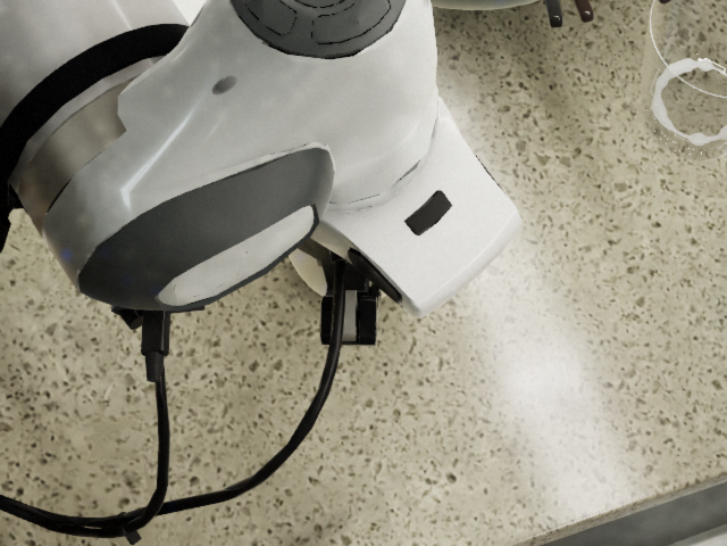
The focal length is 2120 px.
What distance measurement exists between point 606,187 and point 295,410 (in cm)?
22.7

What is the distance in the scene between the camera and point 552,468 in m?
1.161

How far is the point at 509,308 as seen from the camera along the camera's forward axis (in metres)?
1.199

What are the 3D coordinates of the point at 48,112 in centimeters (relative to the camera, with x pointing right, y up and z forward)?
(-12.0, 6.1, 80.7)

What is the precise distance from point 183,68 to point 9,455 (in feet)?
1.372

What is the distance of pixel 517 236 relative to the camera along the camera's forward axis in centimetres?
121.7

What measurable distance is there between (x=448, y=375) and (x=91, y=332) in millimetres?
200

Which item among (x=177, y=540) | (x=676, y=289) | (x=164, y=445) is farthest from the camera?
(x=676, y=289)

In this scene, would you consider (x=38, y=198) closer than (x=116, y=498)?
Yes

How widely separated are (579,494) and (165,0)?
43.0 cm

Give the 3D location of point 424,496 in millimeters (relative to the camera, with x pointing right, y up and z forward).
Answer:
(33, -121, 1151)

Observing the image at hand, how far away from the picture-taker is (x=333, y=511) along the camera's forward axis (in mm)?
1145

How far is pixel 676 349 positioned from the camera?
119.4 cm

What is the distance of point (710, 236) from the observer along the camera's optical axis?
4.014ft

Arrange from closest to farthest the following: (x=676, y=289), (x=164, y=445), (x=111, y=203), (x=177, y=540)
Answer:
1. (x=111, y=203)
2. (x=164, y=445)
3. (x=177, y=540)
4. (x=676, y=289)

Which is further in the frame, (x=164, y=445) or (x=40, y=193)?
(x=164, y=445)

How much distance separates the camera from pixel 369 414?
116.9cm

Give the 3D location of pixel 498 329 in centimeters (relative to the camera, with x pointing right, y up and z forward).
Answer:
(7.6, -3.2, 119.3)

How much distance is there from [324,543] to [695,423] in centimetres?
21.7

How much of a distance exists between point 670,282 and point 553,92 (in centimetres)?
13.7

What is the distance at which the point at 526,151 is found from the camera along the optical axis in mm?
1240

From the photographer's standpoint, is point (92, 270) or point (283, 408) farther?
point (283, 408)

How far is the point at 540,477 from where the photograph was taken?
1159 mm
